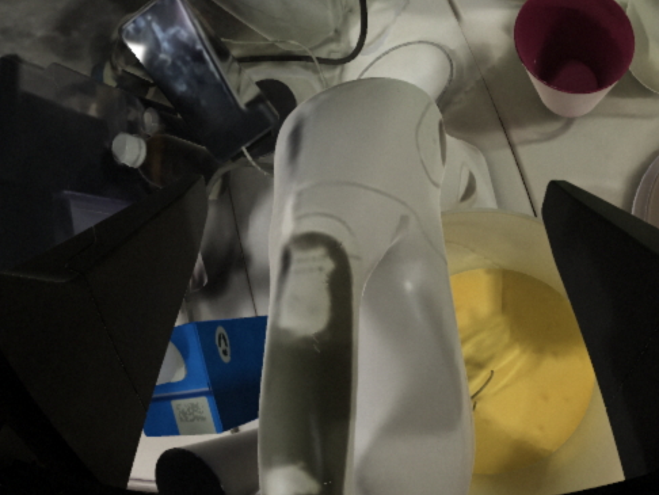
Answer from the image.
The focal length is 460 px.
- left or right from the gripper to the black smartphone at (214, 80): left
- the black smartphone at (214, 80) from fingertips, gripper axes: left: 13.3 centimetres / down: 6.3 centimetres / forward: 31.6 centimetres
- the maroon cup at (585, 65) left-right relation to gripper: right
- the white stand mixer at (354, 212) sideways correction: left: 0.5 centimetres
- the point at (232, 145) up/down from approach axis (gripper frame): down: 13.6 centimetres
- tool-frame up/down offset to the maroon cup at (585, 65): down: 2.9 centimetres
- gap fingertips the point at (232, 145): 37.6 centimetres
